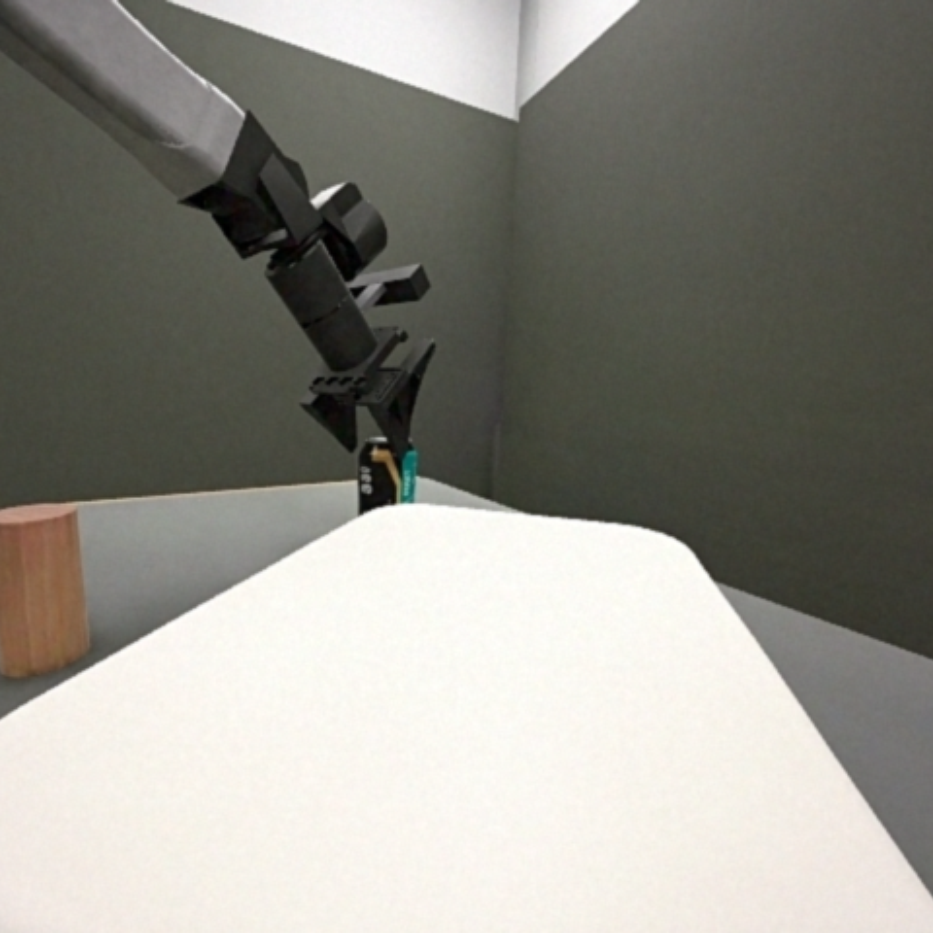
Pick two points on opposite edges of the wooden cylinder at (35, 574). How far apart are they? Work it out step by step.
Actual span ~ 9.9 cm
Edge pixels: (27, 505), (47, 672)
Apparent span = sqrt((47 - 27)**2 + (672 - 505)**2) = 168 px
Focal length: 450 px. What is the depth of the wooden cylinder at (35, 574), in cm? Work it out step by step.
Distance = focal length * actual span / apparent span = 450 * 9.9 / 168 = 26.5 cm
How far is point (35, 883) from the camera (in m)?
0.07
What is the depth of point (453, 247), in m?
1.75
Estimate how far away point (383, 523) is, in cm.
26.8
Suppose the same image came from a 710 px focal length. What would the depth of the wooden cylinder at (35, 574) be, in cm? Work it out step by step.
Distance = focal length * actual span / apparent span = 710 * 9.9 / 168 = 41.8 cm
